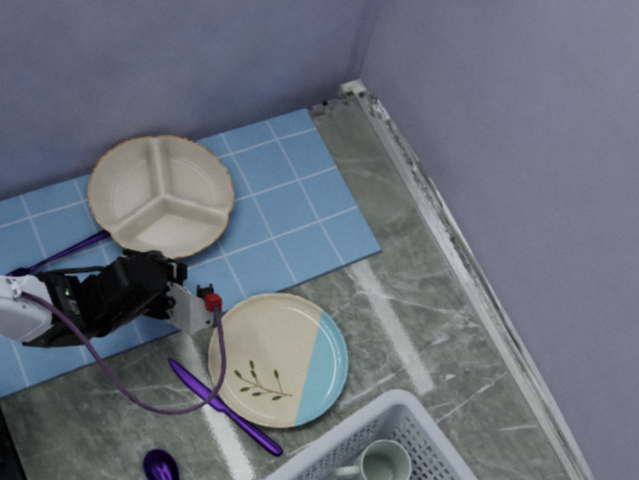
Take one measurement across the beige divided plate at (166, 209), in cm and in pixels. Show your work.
Real span ≈ 22.0 cm
Edges: (89, 178), (231, 210)
Span in pixels = √((231 - 89)² + (210 - 178)²) = 146 px
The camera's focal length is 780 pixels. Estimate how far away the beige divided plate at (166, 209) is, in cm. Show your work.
Distance = focal length × real span / span in pixels = 780 × 22.0 / 146 = 117.5 cm
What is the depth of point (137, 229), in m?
1.187
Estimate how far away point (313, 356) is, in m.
1.174
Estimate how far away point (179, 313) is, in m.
1.032
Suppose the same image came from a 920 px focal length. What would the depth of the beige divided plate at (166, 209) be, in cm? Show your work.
Distance = focal length × real span / span in pixels = 920 × 22.0 / 146 = 138.6 cm
